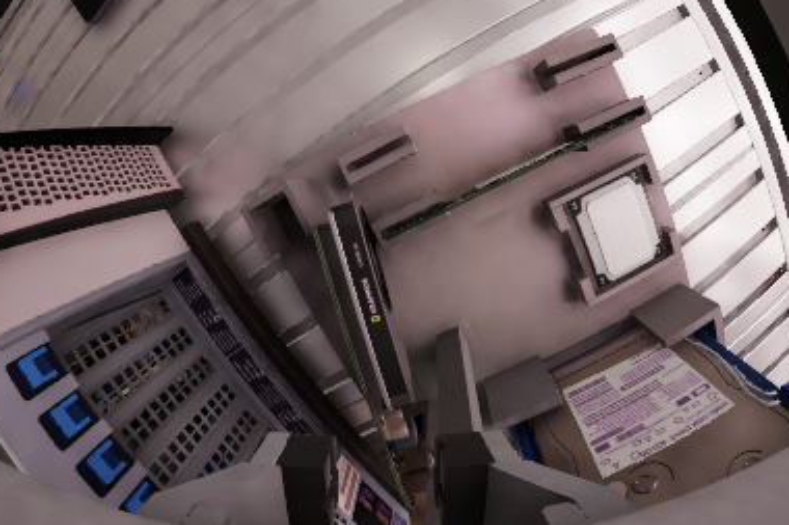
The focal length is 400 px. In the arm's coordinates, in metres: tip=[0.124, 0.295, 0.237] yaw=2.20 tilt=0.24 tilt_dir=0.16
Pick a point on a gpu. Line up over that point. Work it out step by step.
Gpu: at (356, 243)
Going straight down, the gripper lands at: (413, 285)
Error right in the image ~ -0.019 m
Error up in the image ~ 0.036 m
Image right, in the arm's axes = (cos(yaw), sin(yaw)) = (cos(2.20), sin(2.20)) = (-0.589, 0.808)
Image up, in the arm's axes = (-sin(yaw), cos(yaw)) = (-0.808, -0.589)
Move = error right * image right + error up * image up = -0.019 * (-0.589, 0.808) + 0.036 * (-0.808, -0.589) = (-0.018, -0.037) m
Goal = tip + move = (0.124, 0.295) + (-0.018, -0.037) = (0.106, 0.258) m
Distance to move = sqrt((-0.018)**2 + (-0.037)**2) = 0.041 m
Lined up to begin with (within 0.02 m)? 0.041 >= 0.02, so no
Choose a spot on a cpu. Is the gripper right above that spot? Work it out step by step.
Cpu: at (617, 252)
Going straight down, the gripper lands at: (413, 285)
Error right in the image ~ 0.110 m
Error up in the image ~ 0.022 m
Image right, in the arm's axes = (cos(yaw), sin(yaw)) = (cos(2.20), sin(2.20)) = (-0.589, 0.808)
Image up, in the arm's axes = (-sin(yaw), cos(yaw)) = (-0.808, -0.589)
Move = error right * image right + error up * image up = 0.110 * (-0.589, 0.808) + 0.022 * (-0.808, -0.589) = (-0.083, 0.076) m
Goal = tip + move = (0.124, 0.295) + (-0.083, 0.076) = (0.041, 0.371) m
Distance to move = sqrt((-0.083)**2 + 0.076**2) = 0.113 m
Lined up (within 0.02 m)? 0.113 >= 0.02, so no
